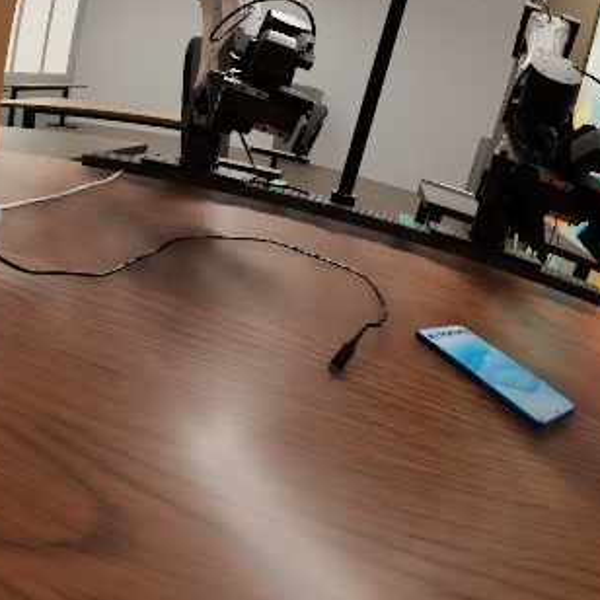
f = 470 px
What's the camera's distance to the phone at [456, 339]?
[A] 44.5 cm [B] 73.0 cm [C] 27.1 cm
[A] 44.5 cm

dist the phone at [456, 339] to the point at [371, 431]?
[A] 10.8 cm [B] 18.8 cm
[B] 18.8 cm

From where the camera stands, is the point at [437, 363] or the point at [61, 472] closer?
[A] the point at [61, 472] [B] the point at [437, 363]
[A] the point at [61, 472]

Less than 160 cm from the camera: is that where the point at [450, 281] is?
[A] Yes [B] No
[A] Yes

